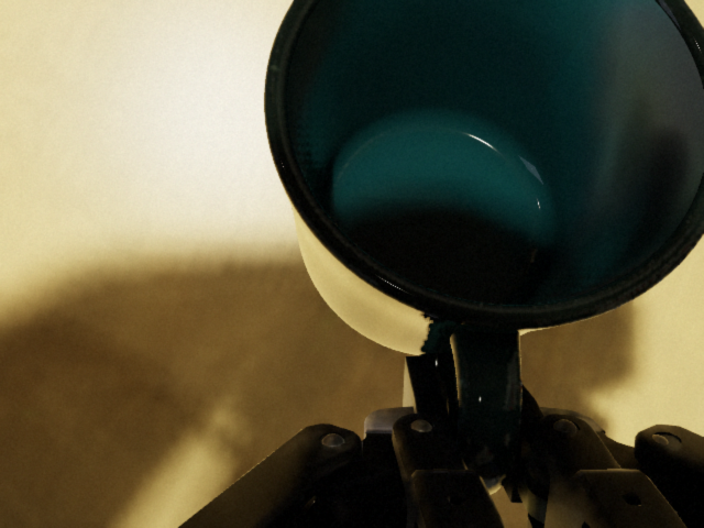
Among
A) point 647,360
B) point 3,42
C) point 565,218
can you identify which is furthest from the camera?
point 647,360

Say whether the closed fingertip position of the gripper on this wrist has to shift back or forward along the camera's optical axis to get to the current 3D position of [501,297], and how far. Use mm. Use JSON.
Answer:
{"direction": "forward", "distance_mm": 40}

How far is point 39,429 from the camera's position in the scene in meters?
0.271

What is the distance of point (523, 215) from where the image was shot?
21.7 centimetres

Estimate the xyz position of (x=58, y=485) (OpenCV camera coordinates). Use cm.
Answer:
(-13.6, 10.3, 27.4)

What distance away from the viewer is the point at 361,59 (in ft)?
0.570

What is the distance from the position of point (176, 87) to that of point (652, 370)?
0.262m

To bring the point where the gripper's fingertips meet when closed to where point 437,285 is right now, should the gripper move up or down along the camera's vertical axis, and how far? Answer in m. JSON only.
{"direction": "up", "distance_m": 0.029}

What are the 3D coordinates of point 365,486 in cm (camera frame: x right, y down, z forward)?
(0.3, 4.3, 11.4)

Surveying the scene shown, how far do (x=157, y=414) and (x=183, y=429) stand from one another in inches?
0.54

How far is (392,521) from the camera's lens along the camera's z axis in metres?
0.118

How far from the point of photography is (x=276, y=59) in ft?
0.427

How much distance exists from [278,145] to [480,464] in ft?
0.265

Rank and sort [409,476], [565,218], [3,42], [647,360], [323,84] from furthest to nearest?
[647,360]
[3,42]
[565,218]
[323,84]
[409,476]

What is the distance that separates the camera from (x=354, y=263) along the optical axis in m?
0.119

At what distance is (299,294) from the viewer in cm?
27.4

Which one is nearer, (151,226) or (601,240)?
(601,240)

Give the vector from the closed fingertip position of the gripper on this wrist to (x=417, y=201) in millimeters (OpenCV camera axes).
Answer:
(-5, -59, 48)

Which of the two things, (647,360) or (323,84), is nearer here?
(323,84)

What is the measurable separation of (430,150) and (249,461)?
167 millimetres

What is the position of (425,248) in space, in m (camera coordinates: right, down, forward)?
(0.026, -0.006, 0.212)

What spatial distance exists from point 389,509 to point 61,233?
0.209 metres

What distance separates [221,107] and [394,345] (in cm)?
14.1

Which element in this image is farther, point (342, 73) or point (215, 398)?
point (215, 398)

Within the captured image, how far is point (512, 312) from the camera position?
11.7 centimetres

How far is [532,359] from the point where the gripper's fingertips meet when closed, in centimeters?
13.1

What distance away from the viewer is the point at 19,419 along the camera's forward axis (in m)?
0.270
